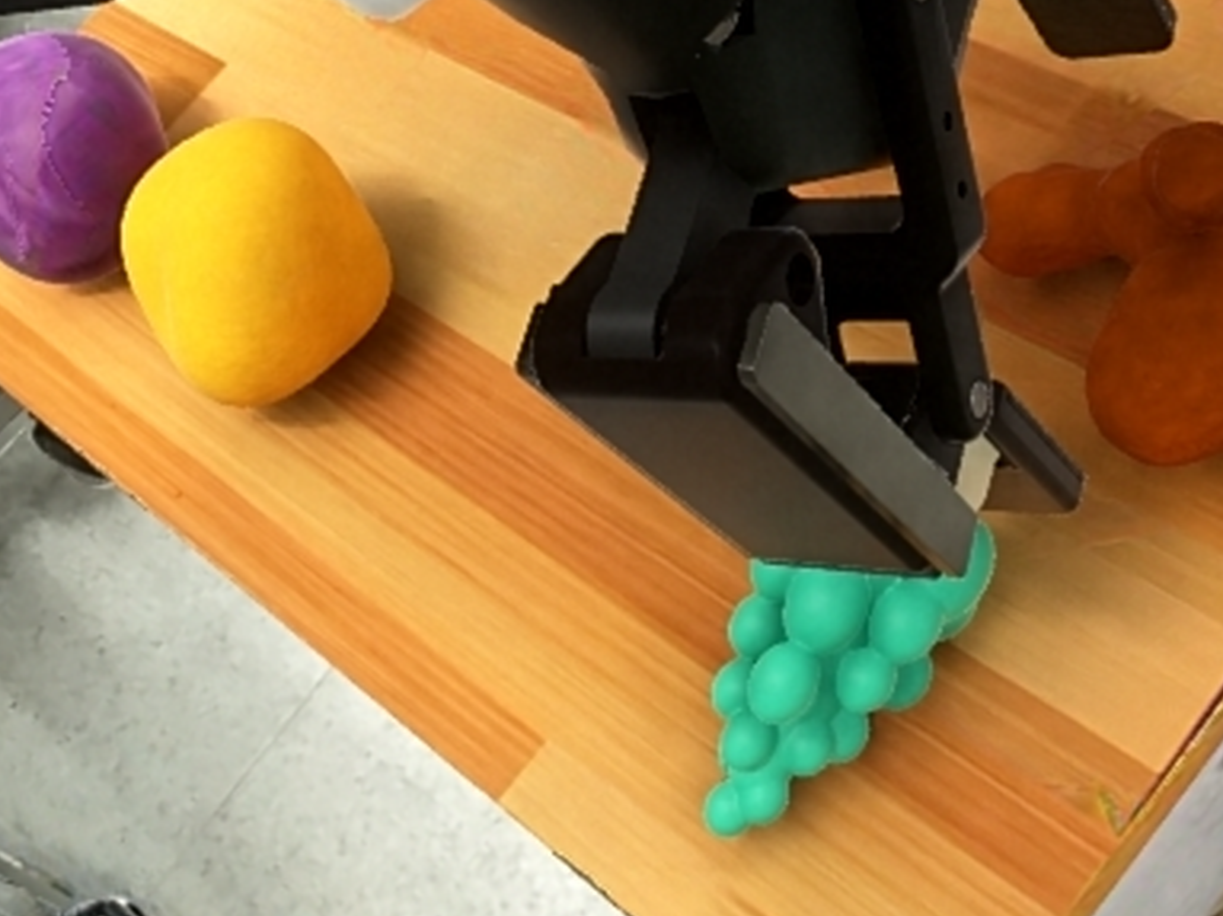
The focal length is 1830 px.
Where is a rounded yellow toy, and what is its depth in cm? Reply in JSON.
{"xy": [231, 199], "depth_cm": 39.6}
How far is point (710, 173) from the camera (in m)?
0.205
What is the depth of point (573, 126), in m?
0.445
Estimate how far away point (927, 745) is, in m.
0.333
